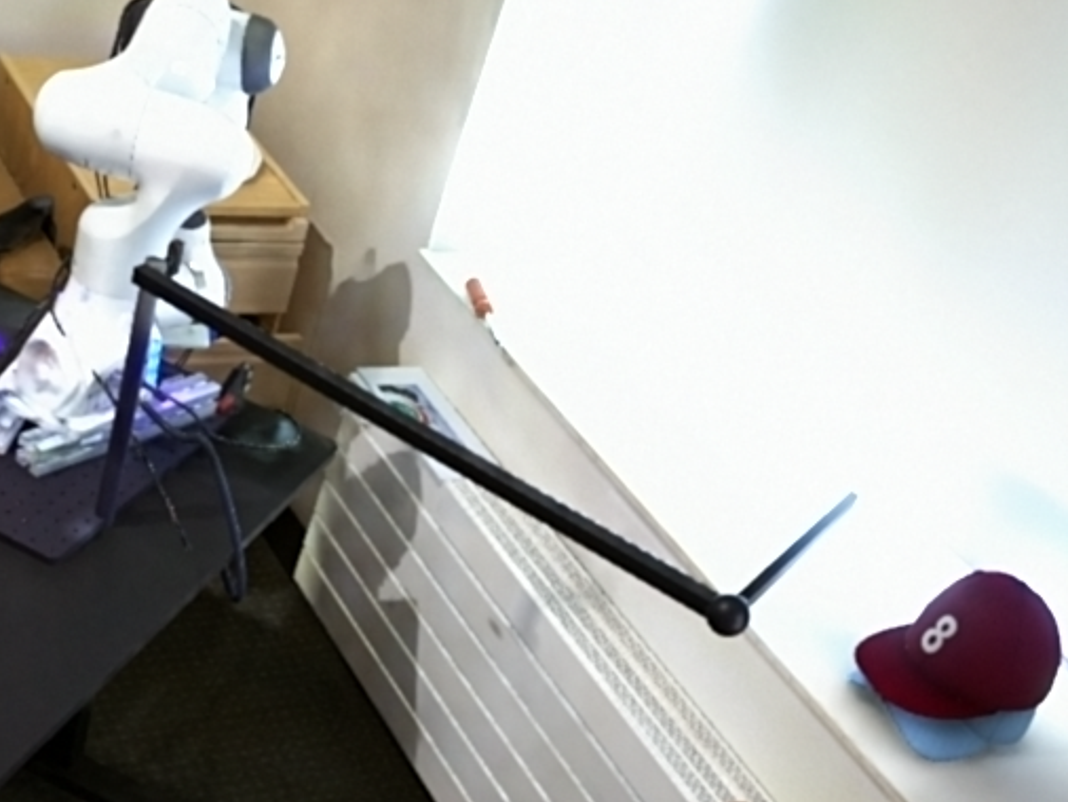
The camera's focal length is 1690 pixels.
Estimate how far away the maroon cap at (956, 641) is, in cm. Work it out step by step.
Actual size ~ 15.6 cm
Endpoints: (929, 599), (1002, 711)
Size in pixels = sqrt((1002 - 929)**2 + (711 - 599)**2) = 134 px
Depth = focal length * actual size / size in pixels = 1690 * 15.6 / 134 = 196.7 cm
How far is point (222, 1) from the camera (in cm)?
213.3
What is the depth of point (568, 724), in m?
2.299
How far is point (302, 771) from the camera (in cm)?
284.4
